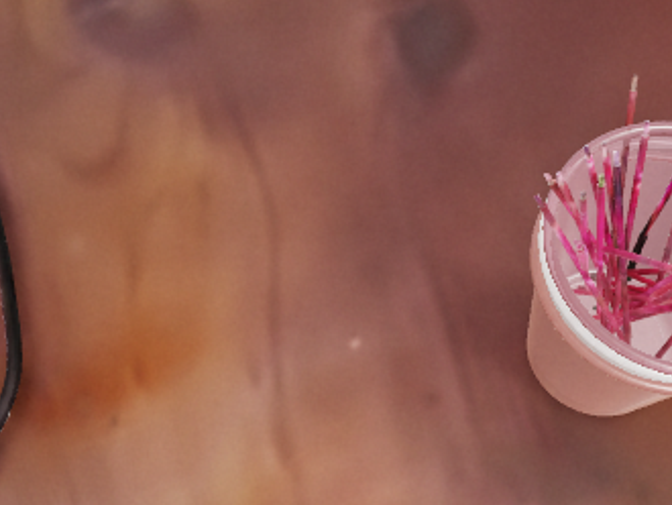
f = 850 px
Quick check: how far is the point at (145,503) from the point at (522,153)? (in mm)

171

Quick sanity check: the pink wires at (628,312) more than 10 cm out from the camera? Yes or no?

yes

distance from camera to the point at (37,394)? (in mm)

261

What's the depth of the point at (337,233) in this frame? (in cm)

28.5

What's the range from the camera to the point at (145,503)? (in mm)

246

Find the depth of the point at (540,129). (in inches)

11.9

